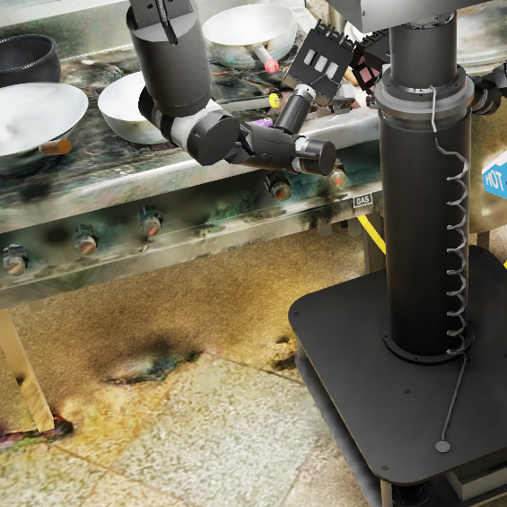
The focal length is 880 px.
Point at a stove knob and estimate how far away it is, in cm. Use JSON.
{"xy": [279, 188], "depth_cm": 202.2}
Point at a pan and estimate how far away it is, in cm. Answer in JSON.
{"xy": [229, 39], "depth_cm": 233.4}
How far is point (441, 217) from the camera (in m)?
1.646
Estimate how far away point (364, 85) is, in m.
2.008
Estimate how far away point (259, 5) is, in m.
2.325
